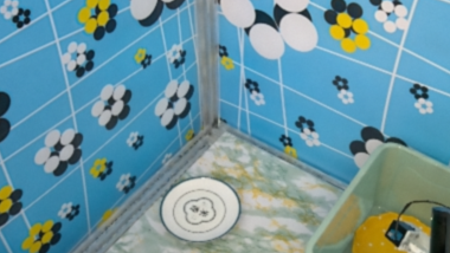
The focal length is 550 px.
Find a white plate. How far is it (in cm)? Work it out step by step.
Pixel: (185, 209)
Endpoints: (159, 209), (241, 209)
Span in pixels = 241 - 159 = 82 px
Physical span ~ 18.2 cm
Distance from the camera = focal length * physical span / span in pixels = 550 * 18.2 / 82 = 122.1 cm
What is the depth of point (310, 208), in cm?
125.6
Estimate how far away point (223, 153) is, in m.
1.37
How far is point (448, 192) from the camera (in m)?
1.12
